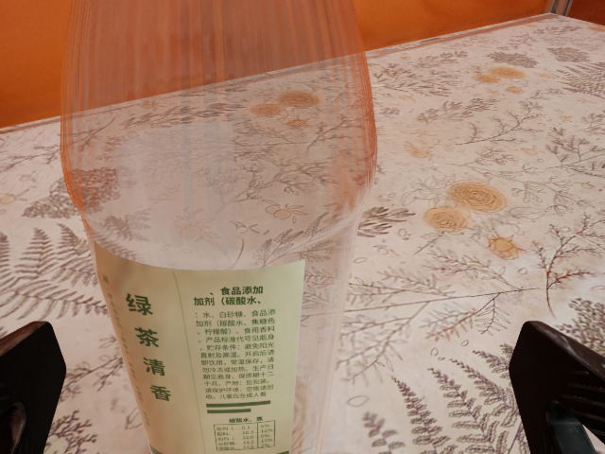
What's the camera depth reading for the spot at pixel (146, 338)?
10.5 cm.
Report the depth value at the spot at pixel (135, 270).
9.2 cm.
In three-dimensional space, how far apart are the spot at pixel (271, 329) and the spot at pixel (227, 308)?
1.2 cm.
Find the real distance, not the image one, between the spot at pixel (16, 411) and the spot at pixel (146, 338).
2.9 cm.
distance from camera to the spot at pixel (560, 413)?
8.4 cm.
